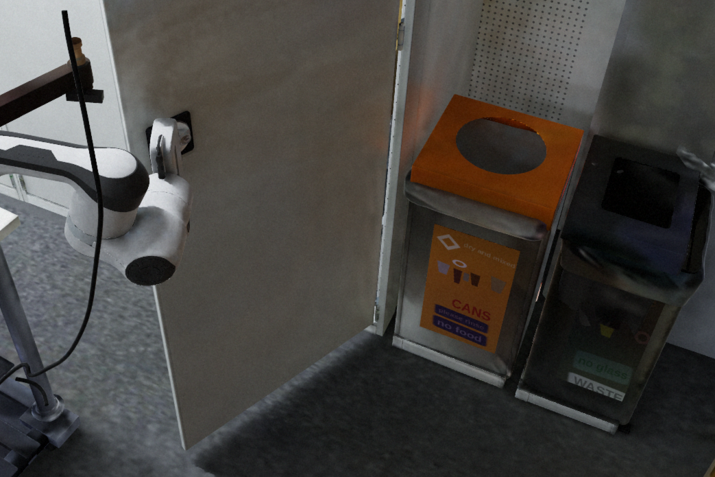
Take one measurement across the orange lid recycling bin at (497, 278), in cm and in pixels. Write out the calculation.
True size ≈ 34.8 cm
Edge pixels: (405, 234), (544, 274)
Size in the image = √((544 − 405)² + (274 − 234)²) = 145 px
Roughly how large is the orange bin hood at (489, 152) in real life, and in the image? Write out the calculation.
True size ≈ 33.7 cm
Edge pixels: (431, 132), (568, 181)
Size in the image = √((568 − 431)² + (181 − 132)²) = 145 px
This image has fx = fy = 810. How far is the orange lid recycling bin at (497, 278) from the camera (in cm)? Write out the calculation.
Depth = focal length × true size / size in the image = 810 × 34.8 / 145 = 194.4 cm
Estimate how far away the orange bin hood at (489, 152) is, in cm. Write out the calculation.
Depth = focal length × true size / size in the image = 810 × 33.7 / 145 = 188.3 cm
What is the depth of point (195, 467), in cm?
201.0
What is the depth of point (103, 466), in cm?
200.9
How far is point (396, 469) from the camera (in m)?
2.015
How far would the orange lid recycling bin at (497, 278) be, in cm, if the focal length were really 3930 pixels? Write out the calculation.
Depth = focal length × true size / size in the image = 3930 × 34.8 / 145 = 943.2 cm
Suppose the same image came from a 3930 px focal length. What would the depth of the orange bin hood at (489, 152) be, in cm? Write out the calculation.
Depth = focal length × true size / size in the image = 3930 × 33.7 / 145 = 913.4 cm
